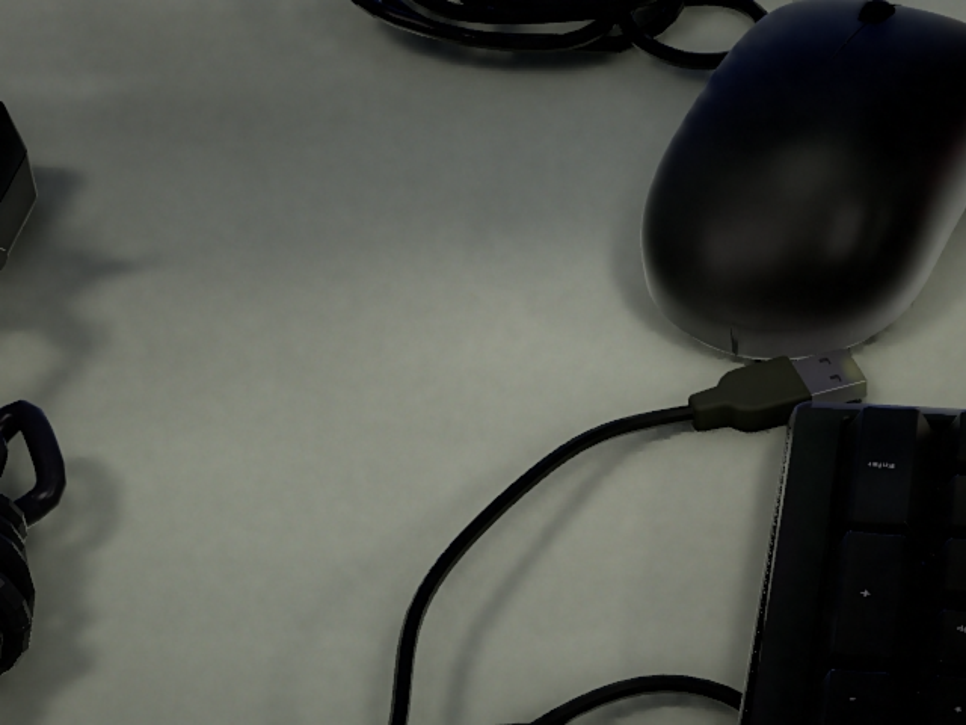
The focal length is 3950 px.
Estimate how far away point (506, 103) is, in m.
0.905
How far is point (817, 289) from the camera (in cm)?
81.7
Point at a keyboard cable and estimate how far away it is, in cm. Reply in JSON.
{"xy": [746, 388], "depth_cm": 81.2}
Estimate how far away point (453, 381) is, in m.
0.830
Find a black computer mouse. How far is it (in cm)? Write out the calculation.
Position in the image: (838, 111)
Edge pixels: (692, 105), (946, 242)
Apparent span = sqrt((946 - 692)^2 + (242 - 105)^2) = 289 px
True span: about 6.2 cm
Distance = focal length * true span / apparent span = 3950 * 6.2 / 289 = 84.7 cm
